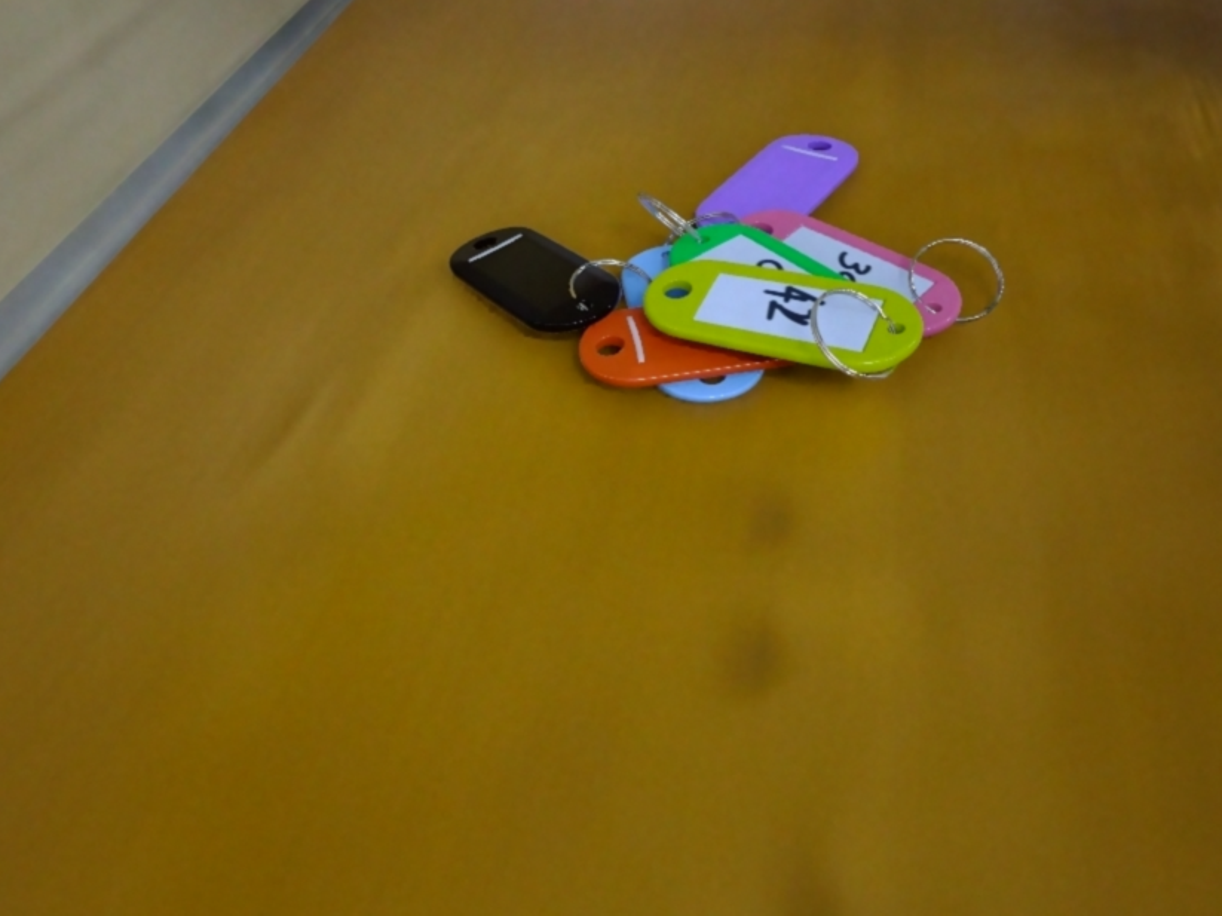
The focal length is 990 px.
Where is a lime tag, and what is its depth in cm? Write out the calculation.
Pixel: (872, 328)
Edges: (650, 282), (918, 344)
Size in the image = √((918 − 650)² + (344 − 282)²) = 275 px
Physical size ≈ 5.0 cm
Depth = focal length × physical size / size in the image = 990 × 5.0 / 275 = 18.0 cm
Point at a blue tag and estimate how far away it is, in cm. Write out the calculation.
Pixel: (729, 388)
Edges: (671, 395), (757, 382)
Size in the image = √((757 − 671)² + (395 − 382)²) = 87 px
Physical size ≈ 1.6 cm
Depth = focal length × physical size / size in the image = 990 × 1.6 / 87 = 18.2 cm
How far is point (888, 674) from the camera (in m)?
0.140
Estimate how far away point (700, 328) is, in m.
0.181
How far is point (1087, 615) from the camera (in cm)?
14.3
